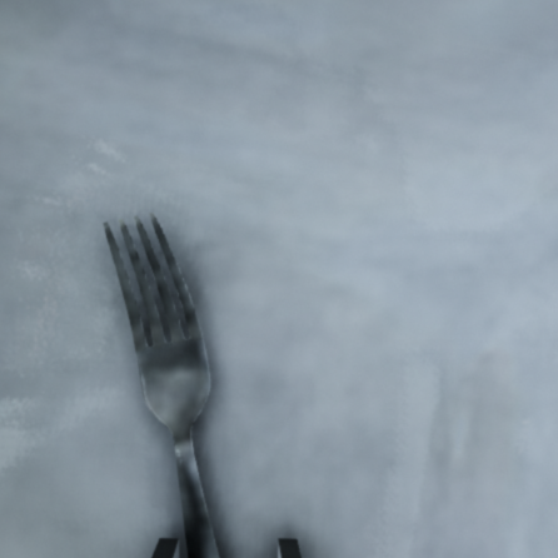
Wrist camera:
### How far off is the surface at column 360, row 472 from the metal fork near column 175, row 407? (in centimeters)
7.0

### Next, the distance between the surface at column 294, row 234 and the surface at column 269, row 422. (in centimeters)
7.0

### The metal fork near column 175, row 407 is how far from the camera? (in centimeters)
13.2

